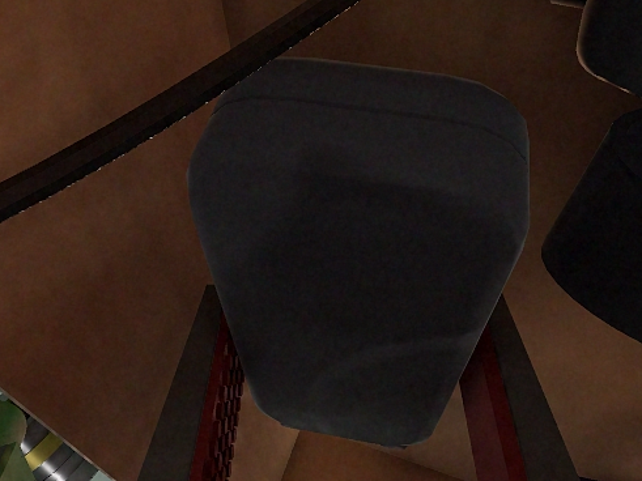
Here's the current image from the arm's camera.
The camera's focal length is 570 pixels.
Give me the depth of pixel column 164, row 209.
4.6 in
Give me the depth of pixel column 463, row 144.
3.0 in
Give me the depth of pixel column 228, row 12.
4.7 in
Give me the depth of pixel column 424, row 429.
5.3 in
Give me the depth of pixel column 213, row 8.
4.5 in
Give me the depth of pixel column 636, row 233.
3.5 in
